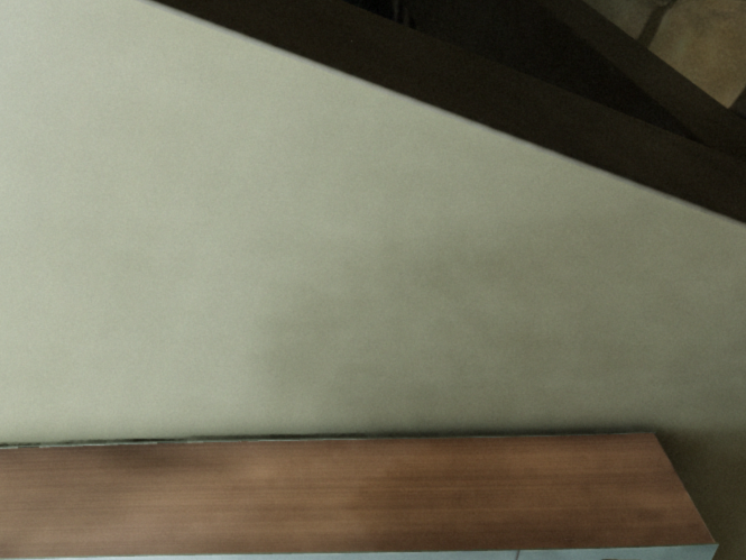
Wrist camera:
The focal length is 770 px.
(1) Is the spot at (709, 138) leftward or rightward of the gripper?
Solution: right
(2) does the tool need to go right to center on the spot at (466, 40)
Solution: Yes
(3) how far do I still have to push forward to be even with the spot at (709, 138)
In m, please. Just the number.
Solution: 0.116
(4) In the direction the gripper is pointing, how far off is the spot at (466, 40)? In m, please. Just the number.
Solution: 0.293
